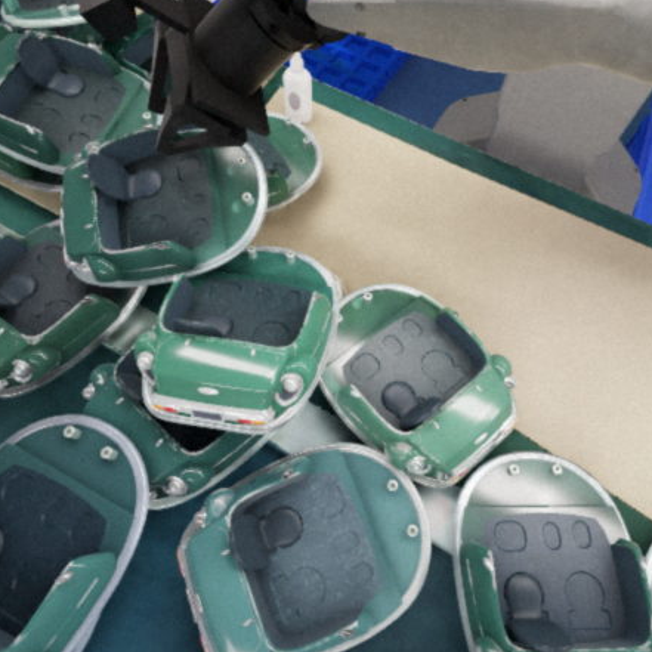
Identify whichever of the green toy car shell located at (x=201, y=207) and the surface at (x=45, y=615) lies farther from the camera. the green toy car shell located at (x=201, y=207)
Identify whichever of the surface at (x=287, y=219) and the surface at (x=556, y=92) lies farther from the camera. the surface at (x=556, y=92)
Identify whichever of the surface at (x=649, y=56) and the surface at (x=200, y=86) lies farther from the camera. the surface at (x=200, y=86)
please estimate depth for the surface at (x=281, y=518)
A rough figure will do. about 39 cm
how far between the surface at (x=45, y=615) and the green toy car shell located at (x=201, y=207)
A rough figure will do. about 32 cm
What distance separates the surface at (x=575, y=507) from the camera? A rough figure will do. about 39 cm
